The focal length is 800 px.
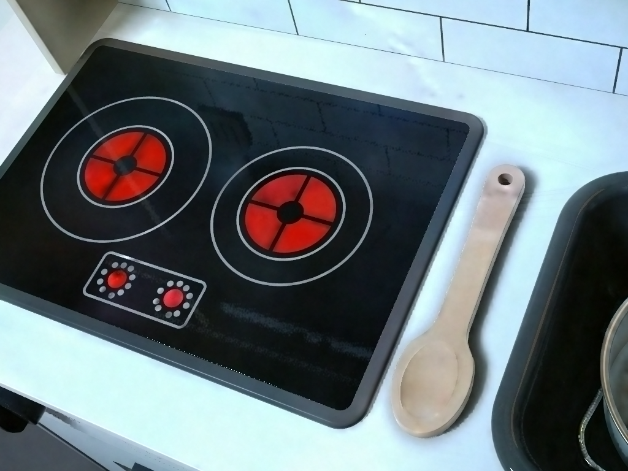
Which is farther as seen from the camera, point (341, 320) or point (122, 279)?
point (122, 279)

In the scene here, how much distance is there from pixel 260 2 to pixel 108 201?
6.19 inches

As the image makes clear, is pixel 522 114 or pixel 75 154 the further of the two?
pixel 75 154

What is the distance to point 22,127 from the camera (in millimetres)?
520

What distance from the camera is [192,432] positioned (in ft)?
1.268

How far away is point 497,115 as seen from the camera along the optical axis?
1.479 feet

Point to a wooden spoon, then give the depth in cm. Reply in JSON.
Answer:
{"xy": [444, 377], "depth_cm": 37.0}

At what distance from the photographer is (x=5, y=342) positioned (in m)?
0.435

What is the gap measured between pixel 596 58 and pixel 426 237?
0.133 meters

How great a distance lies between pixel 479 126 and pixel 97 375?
244 mm

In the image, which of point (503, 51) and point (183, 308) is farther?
point (503, 51)

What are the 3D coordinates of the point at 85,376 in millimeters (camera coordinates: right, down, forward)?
(-118, 73, 414)

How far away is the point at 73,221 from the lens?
46.5 cm

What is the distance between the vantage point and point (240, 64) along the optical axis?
1.680 ft

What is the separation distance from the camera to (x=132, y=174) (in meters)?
0.475

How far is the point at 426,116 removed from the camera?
45.5cm

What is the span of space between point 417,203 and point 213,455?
0.165 m

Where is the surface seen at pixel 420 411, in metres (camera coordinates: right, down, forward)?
(0.048, 0.080, 0.363)
